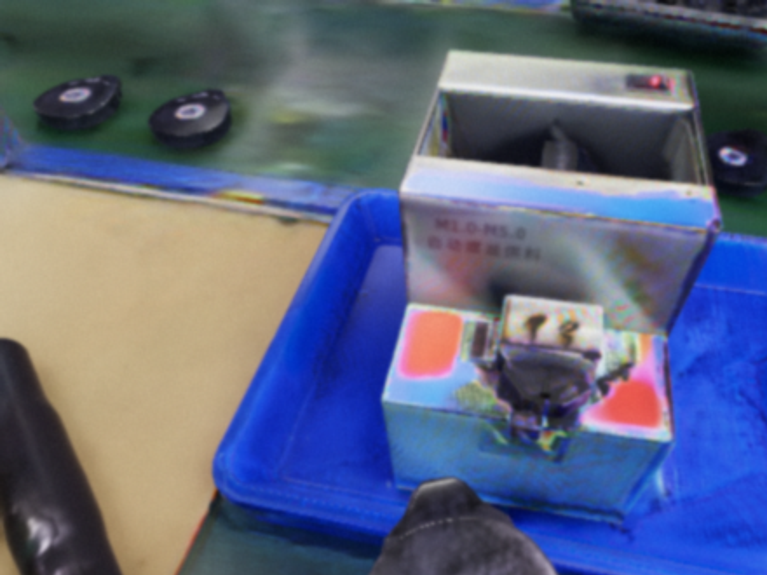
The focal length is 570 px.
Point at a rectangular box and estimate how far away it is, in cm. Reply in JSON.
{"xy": [516, 183], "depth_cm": 23.0}
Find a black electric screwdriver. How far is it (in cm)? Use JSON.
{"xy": [61, 500], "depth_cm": 27.1}
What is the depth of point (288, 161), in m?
0.505
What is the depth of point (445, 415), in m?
0.242
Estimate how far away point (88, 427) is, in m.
0.335
